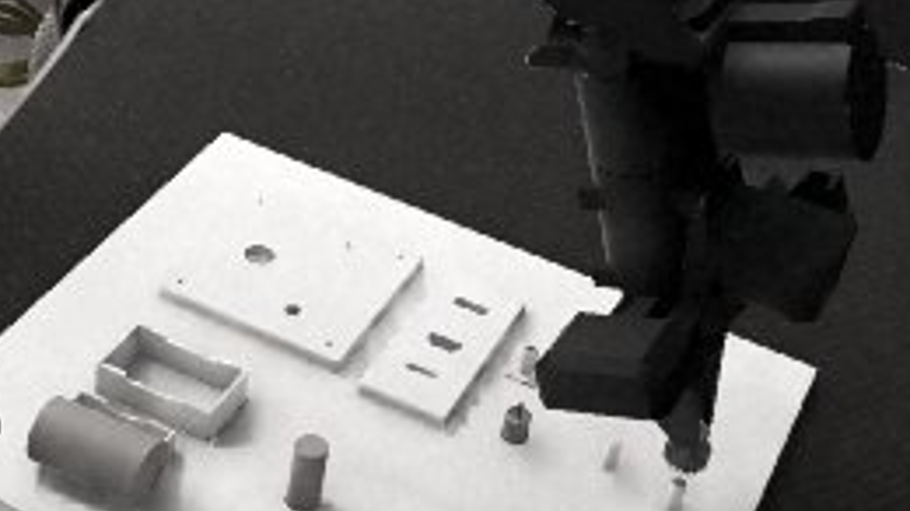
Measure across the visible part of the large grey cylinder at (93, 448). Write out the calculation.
True span: about 6.4 cm
Edge pixels: (35, 422), (160, 479)
Apparent span = sqrt((160 - 35)^2 + (479 - 422)^2) = 137 px
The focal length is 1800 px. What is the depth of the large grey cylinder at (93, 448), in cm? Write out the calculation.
Distance from the camera = focal length * true span / apparent span = 1800 * 6.4 / 137 = 84.1 cm
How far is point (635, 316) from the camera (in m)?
0.79
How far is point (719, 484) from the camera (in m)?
0.93
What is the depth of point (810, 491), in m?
0.94
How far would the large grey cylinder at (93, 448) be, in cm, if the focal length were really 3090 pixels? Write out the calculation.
Distance from the camera = focal length * true span / apparent span = 3090 * 6.4 / 137 = 144.4 cm
